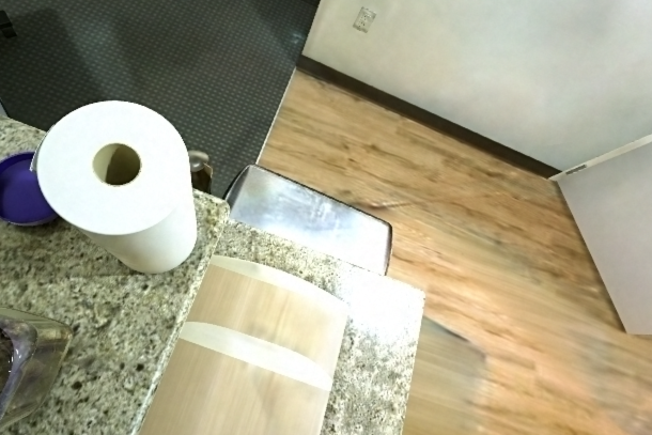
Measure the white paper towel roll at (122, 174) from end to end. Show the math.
Physical span: about 20.3 cm
Endpoints: (55, 125), (196, 229)
Span in the image = sqrt((196 - 55)^2 + (229 - 125)^2) = 175 px
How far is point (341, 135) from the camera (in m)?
1.890
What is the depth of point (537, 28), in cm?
137.4
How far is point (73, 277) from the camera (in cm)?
54.7
